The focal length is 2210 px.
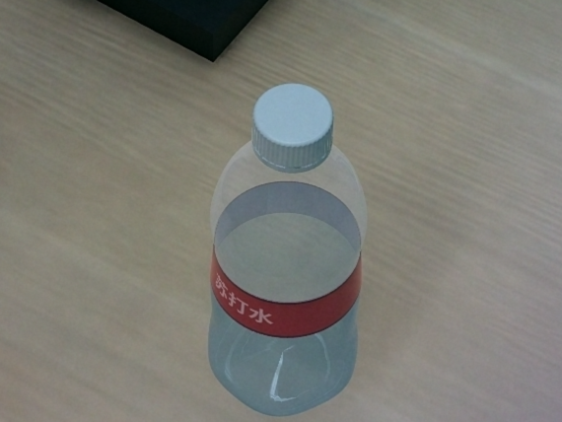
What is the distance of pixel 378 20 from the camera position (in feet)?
3.508

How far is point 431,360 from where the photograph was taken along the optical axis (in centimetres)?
95.8

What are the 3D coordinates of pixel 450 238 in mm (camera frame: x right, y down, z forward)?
(76, 12, 996)

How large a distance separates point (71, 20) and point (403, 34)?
0.525 ft

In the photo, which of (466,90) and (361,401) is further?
(466,90)

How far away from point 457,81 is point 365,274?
120mm

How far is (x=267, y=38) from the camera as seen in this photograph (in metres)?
1.061

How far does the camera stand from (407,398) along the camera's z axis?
3.106ft

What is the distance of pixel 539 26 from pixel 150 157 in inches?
7.97

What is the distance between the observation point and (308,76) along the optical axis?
3.439 feet

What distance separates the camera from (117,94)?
3.410 ft

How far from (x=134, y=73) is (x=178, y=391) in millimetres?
176

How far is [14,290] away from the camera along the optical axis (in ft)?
3.196

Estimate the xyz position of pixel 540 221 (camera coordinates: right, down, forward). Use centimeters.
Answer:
(11.8, 0.5, 100.2)

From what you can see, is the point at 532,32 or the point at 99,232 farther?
the point at 532,32

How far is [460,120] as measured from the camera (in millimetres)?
1035
